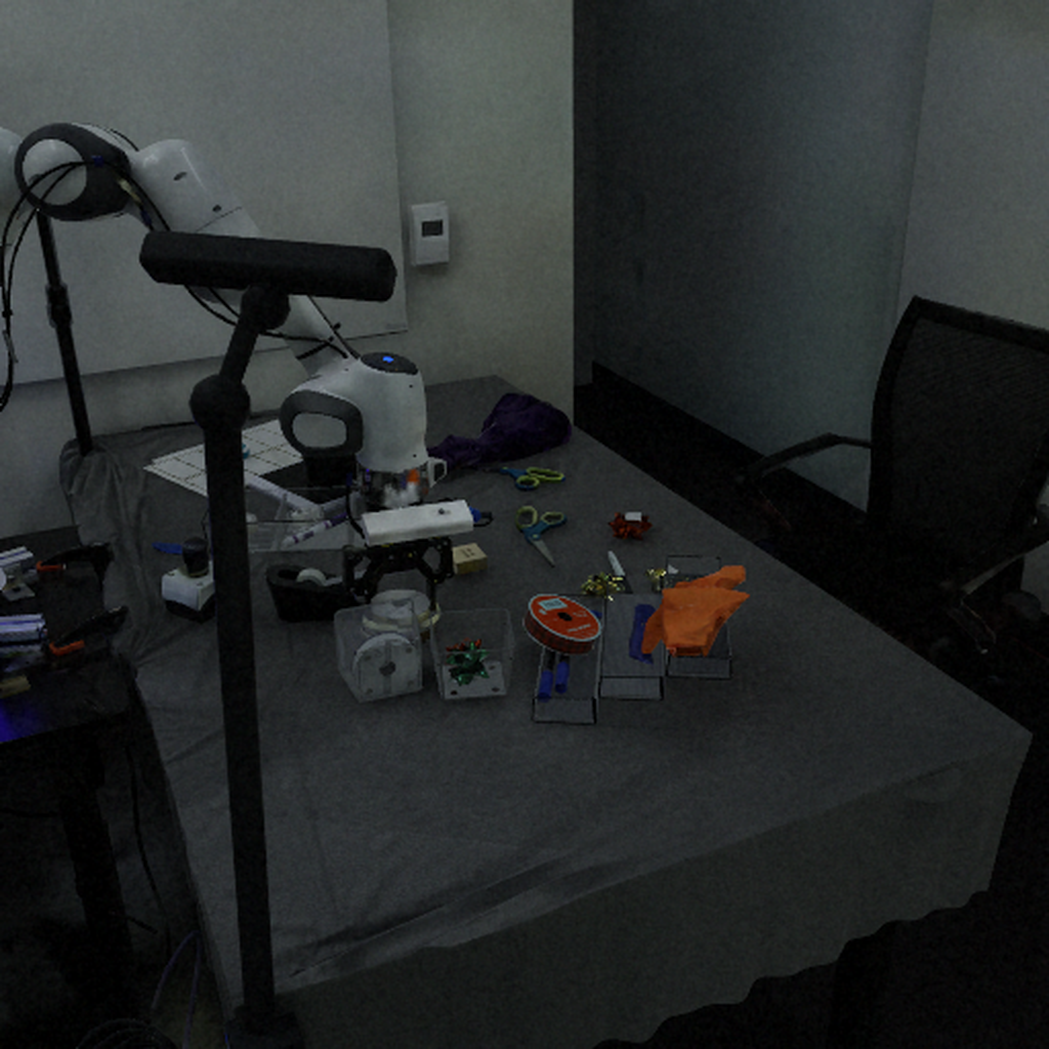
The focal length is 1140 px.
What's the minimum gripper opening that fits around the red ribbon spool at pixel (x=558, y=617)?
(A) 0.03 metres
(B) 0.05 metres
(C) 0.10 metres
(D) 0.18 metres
C
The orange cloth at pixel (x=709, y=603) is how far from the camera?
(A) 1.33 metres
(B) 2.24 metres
A
